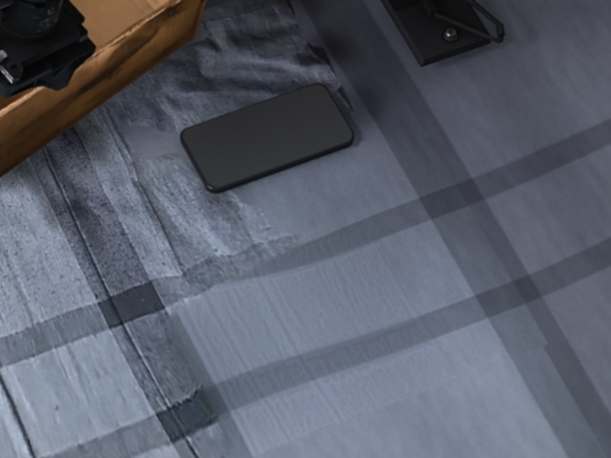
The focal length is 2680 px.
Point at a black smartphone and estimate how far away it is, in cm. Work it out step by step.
Pixel: (284, 131)
Opposite edges: (192, 164), (341, 111)
Size in the image = √((341 - 192)² + (164 - 111)²) = 158 px
True size ≈ 15.5 cm
Distance = focal length · true size / size in the image = 2680 · 15.5 / 158 = 262.9 cm
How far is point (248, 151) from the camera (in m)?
2.534
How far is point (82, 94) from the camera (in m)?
2.517
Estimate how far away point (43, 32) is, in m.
2.292
